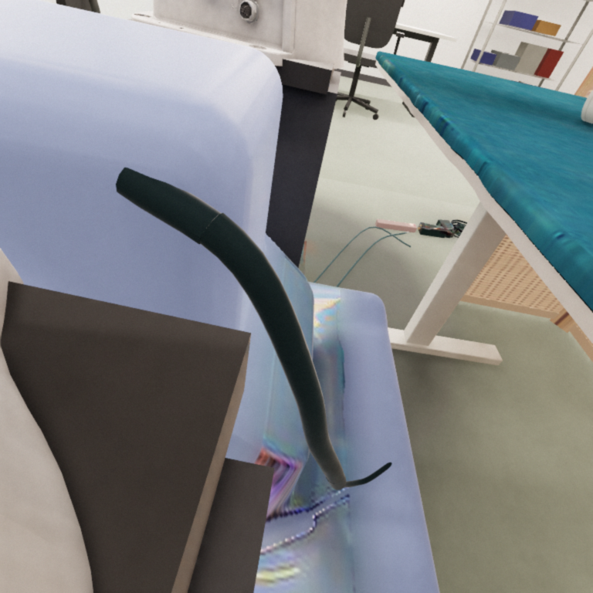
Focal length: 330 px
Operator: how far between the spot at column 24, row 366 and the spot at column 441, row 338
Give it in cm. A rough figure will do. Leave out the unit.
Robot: 122
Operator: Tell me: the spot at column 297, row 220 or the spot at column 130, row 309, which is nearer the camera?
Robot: spot at column 130, row 309
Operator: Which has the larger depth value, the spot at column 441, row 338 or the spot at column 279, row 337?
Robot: spot at column 441, row 338
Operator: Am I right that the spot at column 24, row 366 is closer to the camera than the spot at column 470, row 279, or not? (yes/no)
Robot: Yes
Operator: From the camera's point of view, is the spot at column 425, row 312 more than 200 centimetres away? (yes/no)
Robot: No
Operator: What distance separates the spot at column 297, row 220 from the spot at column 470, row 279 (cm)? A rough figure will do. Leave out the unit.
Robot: 68
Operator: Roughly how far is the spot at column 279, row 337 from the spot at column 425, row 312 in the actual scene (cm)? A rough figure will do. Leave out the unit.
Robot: 94
